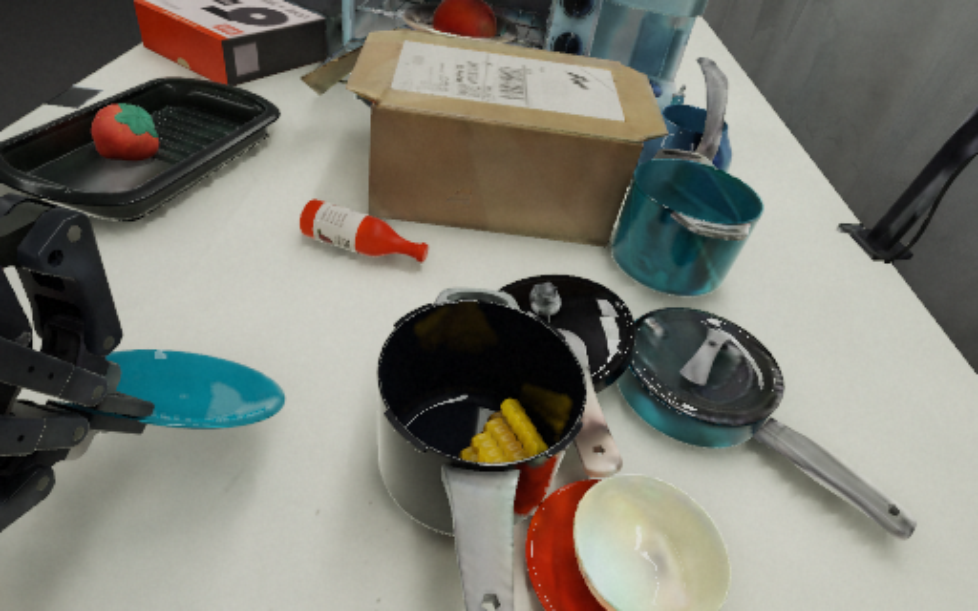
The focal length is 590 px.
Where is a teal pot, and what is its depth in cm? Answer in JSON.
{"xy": [686, 247], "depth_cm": 48.5}
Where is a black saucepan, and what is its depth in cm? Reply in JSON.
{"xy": [440, 379], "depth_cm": 38.8}
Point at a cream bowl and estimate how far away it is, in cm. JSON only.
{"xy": [648, 548], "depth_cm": 33.4}
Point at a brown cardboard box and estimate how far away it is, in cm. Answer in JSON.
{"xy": [438, 111], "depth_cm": 47.9}
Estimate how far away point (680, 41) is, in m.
0.790
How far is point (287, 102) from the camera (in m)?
0.701
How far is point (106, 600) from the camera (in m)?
0.279
